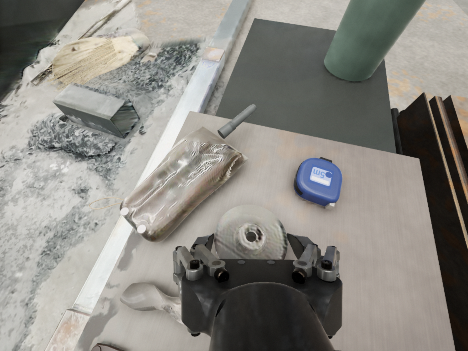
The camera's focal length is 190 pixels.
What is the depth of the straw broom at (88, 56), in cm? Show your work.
Physical span ≈ 36.1 cm
Edges: (53, 74), (141, 32)
Apparent span = sqrt((141 - 53)^2 + (74 - 32)^2) = 98 px
Depth = focal length * physical span / apparent span = 190 * 36.1 / 98 = 70.0 cm
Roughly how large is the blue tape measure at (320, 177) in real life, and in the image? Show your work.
Physical span ≈ 6.8 cm
Edges: (310, 201), (328, 159)
Apparent span = sqrt((328 - 310)^2 + (201 - 159)^2) = 46 px
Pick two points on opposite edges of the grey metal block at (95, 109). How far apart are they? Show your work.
Physical span ≈ 12.3 cm
Edges: (90, 127), (102, 90)
Apparent span = sqrt((102 - 90)^2 + (127 - 90)^2) = 39 px
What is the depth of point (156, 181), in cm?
23.3
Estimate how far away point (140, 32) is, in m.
0.793
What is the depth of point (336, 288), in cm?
10.3
